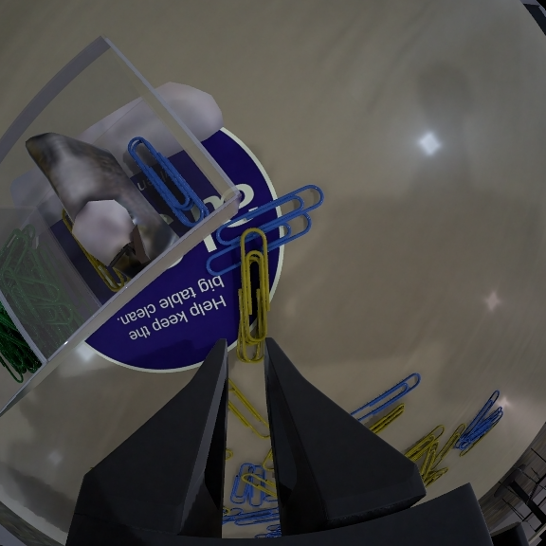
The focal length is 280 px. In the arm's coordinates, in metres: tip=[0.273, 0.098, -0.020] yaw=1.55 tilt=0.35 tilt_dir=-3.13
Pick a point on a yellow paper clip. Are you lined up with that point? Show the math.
Yellow paper clip: pixel (243, 343)
Spot straight below the gripper: (245, 335)
Gap right in the picture ≈ -0.002 m
Gap up in the picture ≈ -0.004 m
Picture right, in the arm's axes = (cos(yaw), sin(yaw)) = (cos(1.55), sin(1.55)) = (0.021, 1.000)
Picture up, in the arm's axes = (-sin(yaw), cos(yaw)) = (-1.000, 0.021)
Move = gap right × picture right + gap up × picture up = -0.002 × (0.021, 1.000) + (-0.004) × (-1.000, 0.021) = (0.004, -0.002) m
New position = tip + move = (0.273, 0.098) + (0.004, -0.002) = (0.277, 0.096) m
Distance to move = √(0.004² + (-0.002)²) = 0.004 m
Lined up (within 0.02 m)? 0.004 < 0.02, so yes
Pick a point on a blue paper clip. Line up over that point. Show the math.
Blue paper clip: pixel (266, 206)
Spot straight below the gripper: (245, 335)
Gap right in the picture ≈ 0.010 m
Gap up in the picture ≈ 0.057 m
Picture right, in the arm's axes = (cos(yaw), sin(yaw)) = (cos(1.55), sin(1.55)) = (0.021, 1.000)
Picture up, in the arm's axes = (-sin(yaw), cos(yaw)) = (-1.000, 0.021)
Move = gap right × picture right + gap up × picture up = 0.010 × (0.021, 1.000) + 0.057 × (-1.000, 0.021) = (-0.057, 0.011) m
New position = tip + move = (0.273, 0.098) + (-0.057, 0.011) = (0.216, 0.109) m
Distance to move = √((-0.057)² + 0.011²) = 0.058 m
Lined up before moving (within 0.02 m)? 0.058 ≥ 0.02, so no
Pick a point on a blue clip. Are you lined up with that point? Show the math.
Blue clip: pixel (151, 176)
Spot straight below the gripper: (245, 335)
Gap right in the picture ≈ -0.040 m
Gap up in the picture ≈ 0.072 m
Picture right, in the arm's axes = (cos(yaw), sin(yaw)) = (cos(1.55), sin(1.55)) = (0.021, 1.000)
Picture up, in the arm's axes = (-sin(yaw), cos(yaw)) = (-1.000, 0.021)
Move = gap right × picture right + gap up × picture up = -0.040 × (0.021, 1.000) + 0.072 × (-1.000, 0.021) = (-0.073, -0.038) m
New position = tip + move = (0.273, 0.098) + (-0.073, -0.038) = (0.200, 0.060) m
Distance to move = √((-0.073)² + (-0.038)²) = 0.082 m
Lined up (within 0.02 m)? 0.082 ≥ 0.02, so no
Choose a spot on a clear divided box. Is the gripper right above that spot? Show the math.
Clear divided box: pixel (93, 158)
Spot straight below the gripper: (245, 335)
Gap right in the picture ≈ -0.055 m
Gap up in the picture ≈ 0.077 m
Picture right, in the arm's axes = (cos(yaw), sin(yaw)) = (cos(1.55), sin(1.55)) = (0.021, 1.000)
Picture up, in the arm's axes = (-sin(yaw), cos(yaw)) = (-1.000, 0.021)
Move = gap right × picture right + gap up × picture up = -0.055 × (0.021, 1.000) + 0.077 × (-1.000, 0.021) = (-0.078, -0.053) m
New position = tip + move = (0.273, 0.098) + (-0.078, -0.053) = (0.195, 0.045) m
Distance to move = √((-0.078)² + (-0.053)²) = 0.094 m
Lined up (within 0.02 m)? 0.094 ≥ 0.02, so no
